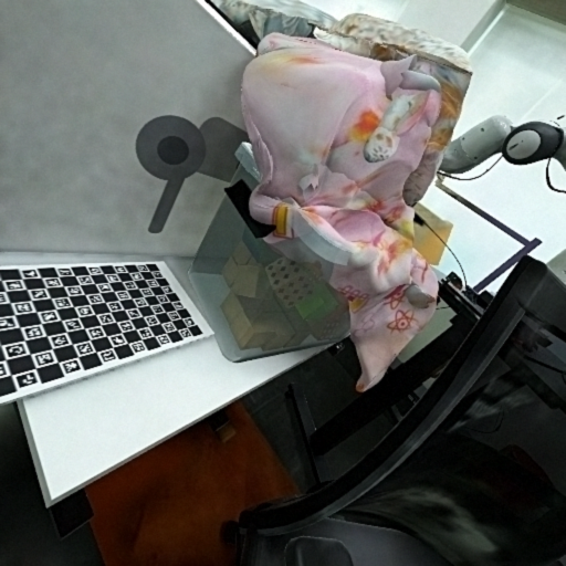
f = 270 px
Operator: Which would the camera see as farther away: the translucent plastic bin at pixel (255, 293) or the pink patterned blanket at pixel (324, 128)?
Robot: The translucent plastic bin
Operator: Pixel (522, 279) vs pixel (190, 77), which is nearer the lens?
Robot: Pixel (522, 279)
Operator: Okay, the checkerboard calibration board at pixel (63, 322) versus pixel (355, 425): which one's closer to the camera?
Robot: The checkerboard calibration board at pixel (63, 322)
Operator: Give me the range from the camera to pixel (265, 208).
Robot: Approx. 36.9cm
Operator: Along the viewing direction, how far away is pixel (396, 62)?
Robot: Approx. 33.8cm
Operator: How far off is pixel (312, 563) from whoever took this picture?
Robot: Approx. 21.3cm
